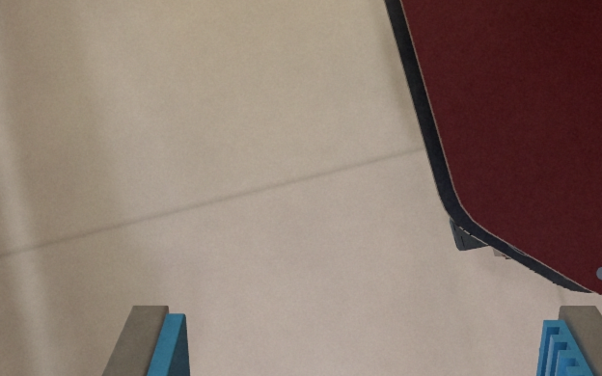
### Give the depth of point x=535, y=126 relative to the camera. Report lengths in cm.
71.6 cm

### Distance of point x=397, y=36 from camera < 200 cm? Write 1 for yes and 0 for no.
1

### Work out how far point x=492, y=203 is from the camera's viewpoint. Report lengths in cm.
71.1 cm

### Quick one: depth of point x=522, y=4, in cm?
72.5 cm

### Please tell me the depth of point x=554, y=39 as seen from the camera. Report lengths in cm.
72.2 cm

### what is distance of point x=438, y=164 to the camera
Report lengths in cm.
80.8 cm

